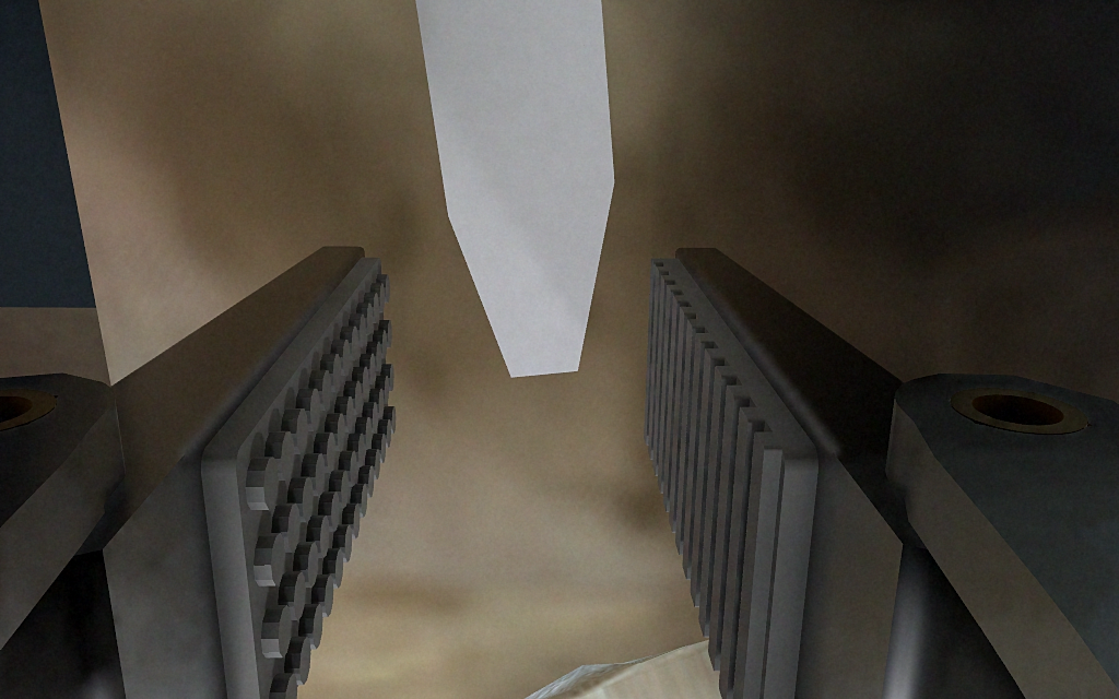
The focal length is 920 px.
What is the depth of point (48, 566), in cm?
3.6
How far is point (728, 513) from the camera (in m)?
0.06
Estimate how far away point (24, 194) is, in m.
0.64
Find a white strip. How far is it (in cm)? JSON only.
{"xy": [527, 99], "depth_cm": 10.1}
